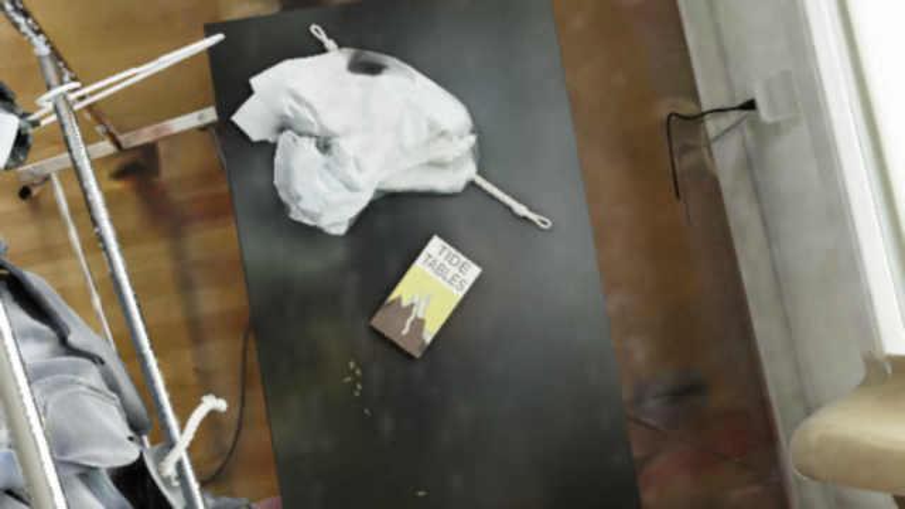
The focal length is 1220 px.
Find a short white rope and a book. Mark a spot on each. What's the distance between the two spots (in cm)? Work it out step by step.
Short white rope: pixel (480, 180), depth ≈ 192.4 cm
Book: pixel (434, 276), depth ≈ 189.6 cm
Difference across the image ≈ 16.7 cm
Depth difference = 192.4 − 189.6 = 2.8 cm
Straight-line distance = √(difference across the image² + depth difference²) = √(16.7² + 2.8²) = 16.9 cm
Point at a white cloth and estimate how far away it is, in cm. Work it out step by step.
Location: (352, 103)
Edge pixels: (274, 162), (453, 96)
Size in pixels = √((453 − 274)² + (162 − 96)²) = 191 px
True size ≈ 29.5 cm
Depth = focal length × true size / size in pixels = 1220 × 29.5 / 191 = 188.4 cm
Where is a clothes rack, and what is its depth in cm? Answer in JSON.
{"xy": [74, 157], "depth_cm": 144.5}
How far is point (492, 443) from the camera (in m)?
1.909
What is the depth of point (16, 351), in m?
0.686
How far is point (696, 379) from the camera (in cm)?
242.9
